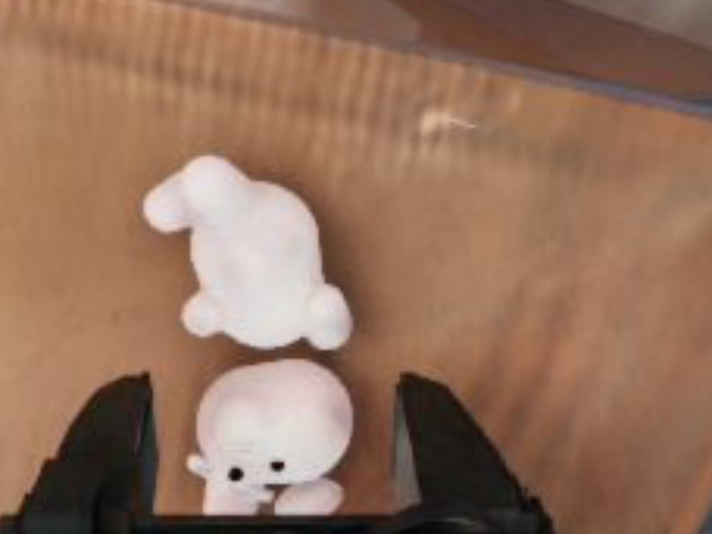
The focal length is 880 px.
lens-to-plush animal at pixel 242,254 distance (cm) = 19
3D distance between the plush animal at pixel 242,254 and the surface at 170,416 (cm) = 7
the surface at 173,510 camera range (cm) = 25
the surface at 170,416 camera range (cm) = 24
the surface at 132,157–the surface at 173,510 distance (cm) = 10
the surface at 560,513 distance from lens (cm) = 26
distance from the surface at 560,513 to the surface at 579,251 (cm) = 8
